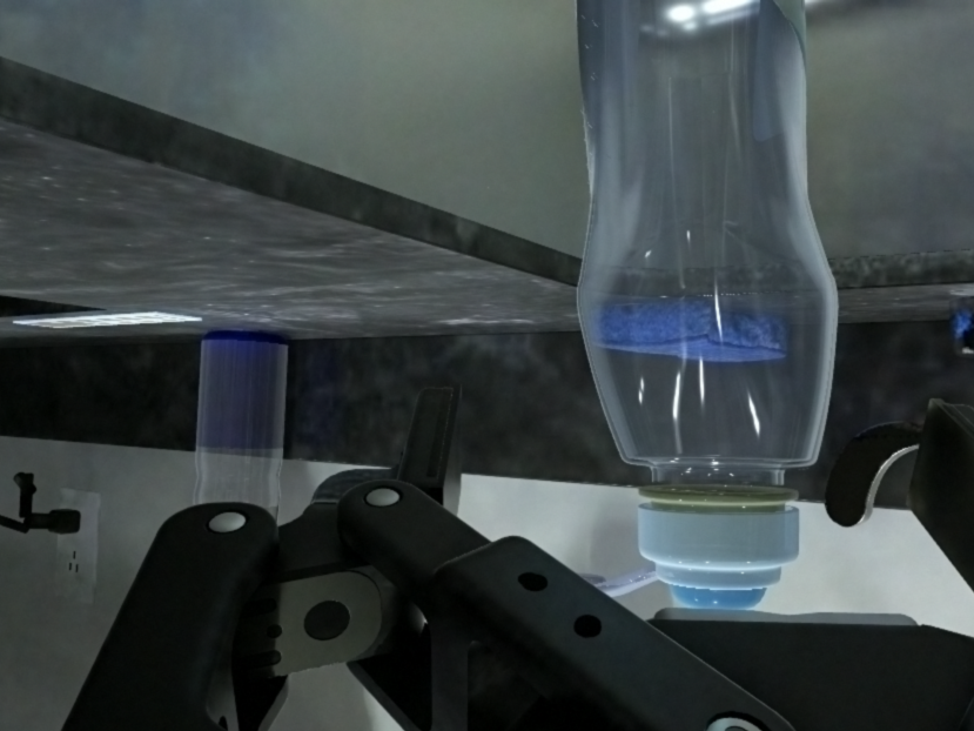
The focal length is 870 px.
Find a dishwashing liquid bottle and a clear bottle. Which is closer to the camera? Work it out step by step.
Dishwashing liquid bottle: at (705, 284), depth ≈ 14.8 cm
Clear bottle: at (240, 400), depth ≈ 65.5 cm
Comparison: 14.8 < 65.5
Answer: dishwashing liquid bottle
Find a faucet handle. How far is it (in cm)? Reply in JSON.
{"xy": [840, 503], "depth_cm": 45.6}
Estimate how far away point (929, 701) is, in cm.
8.7
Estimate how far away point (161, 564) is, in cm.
10.0
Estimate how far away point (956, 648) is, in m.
0.094
